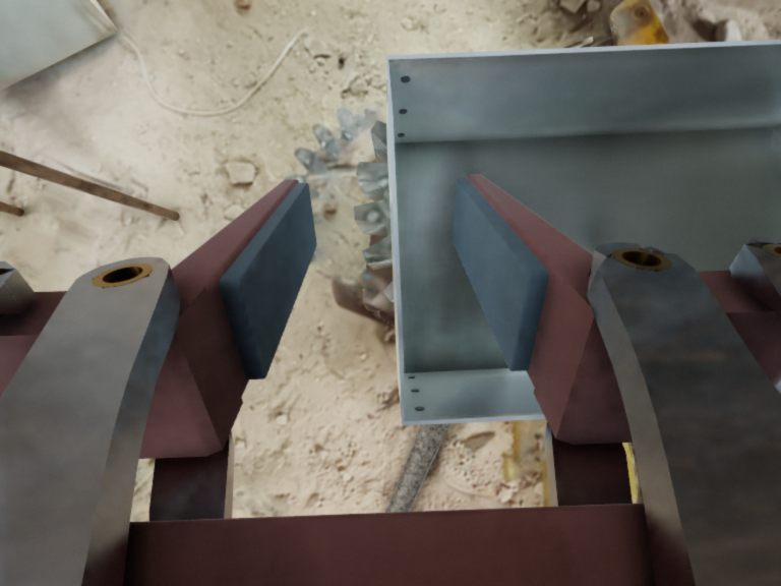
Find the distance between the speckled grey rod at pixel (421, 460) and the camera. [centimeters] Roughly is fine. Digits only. 29
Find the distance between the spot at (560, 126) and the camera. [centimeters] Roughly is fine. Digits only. 13
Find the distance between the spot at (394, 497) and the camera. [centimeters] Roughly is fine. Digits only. 29
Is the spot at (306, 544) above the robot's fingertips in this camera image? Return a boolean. false
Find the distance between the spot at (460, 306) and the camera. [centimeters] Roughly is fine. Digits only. 14
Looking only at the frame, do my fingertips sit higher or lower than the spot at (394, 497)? higher
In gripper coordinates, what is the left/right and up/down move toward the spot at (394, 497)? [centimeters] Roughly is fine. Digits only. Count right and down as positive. [+1, +26]
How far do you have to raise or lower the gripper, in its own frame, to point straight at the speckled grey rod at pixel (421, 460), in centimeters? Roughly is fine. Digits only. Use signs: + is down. +23
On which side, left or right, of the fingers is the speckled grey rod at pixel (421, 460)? right
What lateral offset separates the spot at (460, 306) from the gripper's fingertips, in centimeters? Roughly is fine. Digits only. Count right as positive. +3
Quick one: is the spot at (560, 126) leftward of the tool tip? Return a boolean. false
